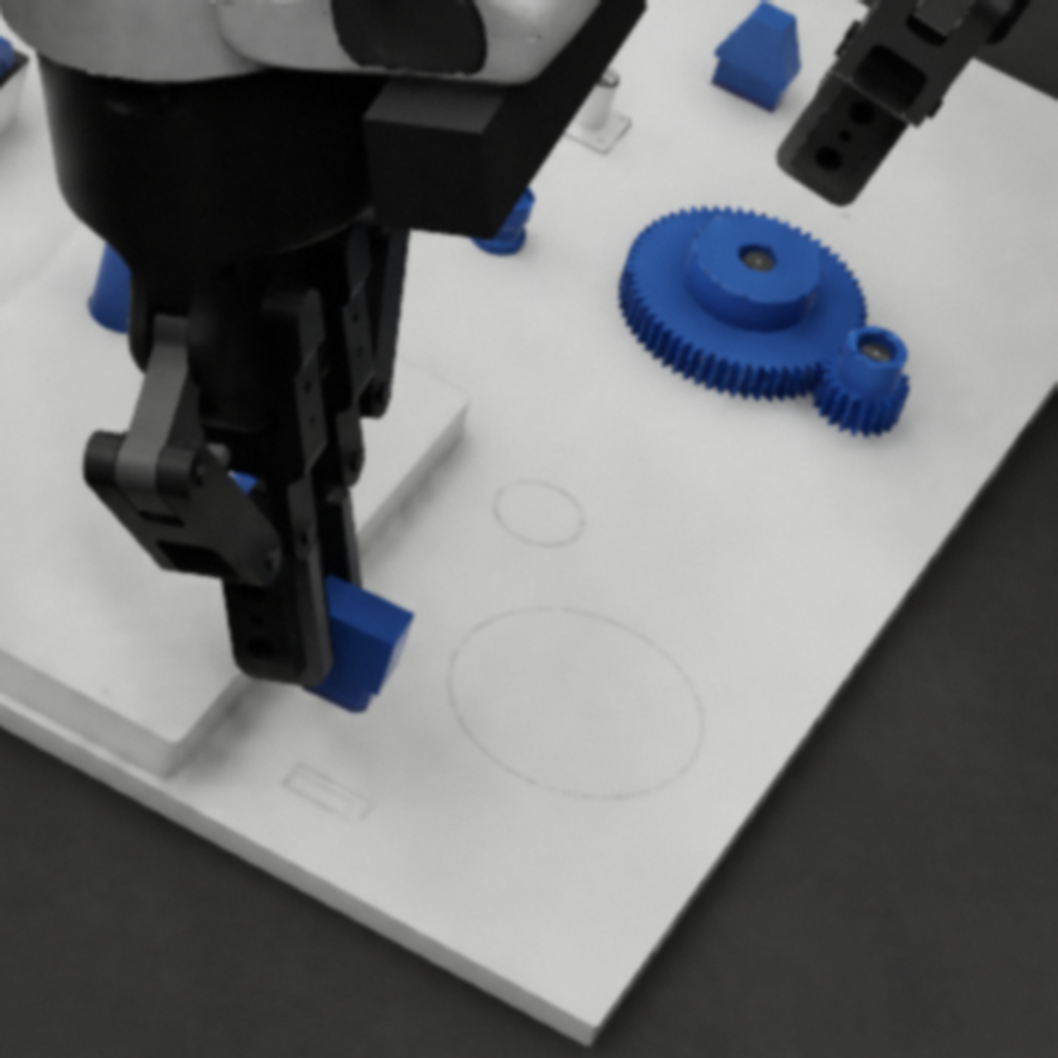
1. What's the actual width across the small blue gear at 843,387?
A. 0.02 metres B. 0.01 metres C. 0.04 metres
A
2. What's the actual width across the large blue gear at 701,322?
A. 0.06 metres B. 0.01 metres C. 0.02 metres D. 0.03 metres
A
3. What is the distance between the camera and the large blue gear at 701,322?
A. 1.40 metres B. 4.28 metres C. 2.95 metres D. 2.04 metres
A
